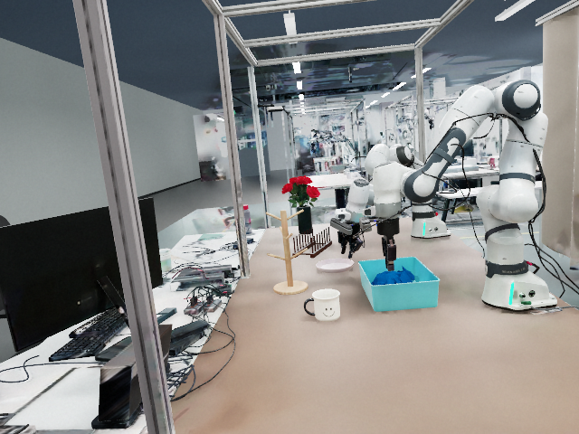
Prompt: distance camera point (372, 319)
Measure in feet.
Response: 4.6 ft.

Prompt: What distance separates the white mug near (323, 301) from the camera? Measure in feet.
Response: 4.6 ft.

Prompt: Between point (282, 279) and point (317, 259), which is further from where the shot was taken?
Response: Point (317, 259).

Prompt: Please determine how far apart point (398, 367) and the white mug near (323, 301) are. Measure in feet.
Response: 1.2 ft.

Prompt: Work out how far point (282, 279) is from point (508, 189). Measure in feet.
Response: 3.3 ft.

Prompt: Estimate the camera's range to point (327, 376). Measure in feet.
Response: 3.6 ft.

